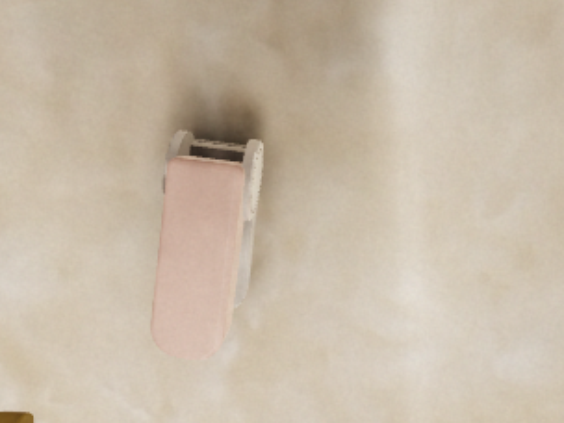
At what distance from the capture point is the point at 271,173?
0.574 ft

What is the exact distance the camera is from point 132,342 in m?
0.207

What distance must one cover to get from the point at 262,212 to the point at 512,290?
90mm

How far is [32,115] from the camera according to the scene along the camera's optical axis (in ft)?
0.580

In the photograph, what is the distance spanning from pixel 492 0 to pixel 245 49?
74mm

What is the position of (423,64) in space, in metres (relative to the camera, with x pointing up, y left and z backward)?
(0.045, -0.043, -0.158)

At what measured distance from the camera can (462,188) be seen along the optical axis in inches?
6.70

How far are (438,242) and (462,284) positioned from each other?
1.8 cm

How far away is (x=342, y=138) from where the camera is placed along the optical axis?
0.168m

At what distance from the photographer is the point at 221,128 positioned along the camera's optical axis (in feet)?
0.562

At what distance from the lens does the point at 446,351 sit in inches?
7.55

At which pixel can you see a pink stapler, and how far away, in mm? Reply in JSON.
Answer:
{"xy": [212, 282], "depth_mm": 149}

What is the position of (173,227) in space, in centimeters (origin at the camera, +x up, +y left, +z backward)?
(-0.5, 3.2, -14.8)

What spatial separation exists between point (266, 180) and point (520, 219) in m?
0.084

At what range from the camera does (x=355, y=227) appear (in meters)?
0.179
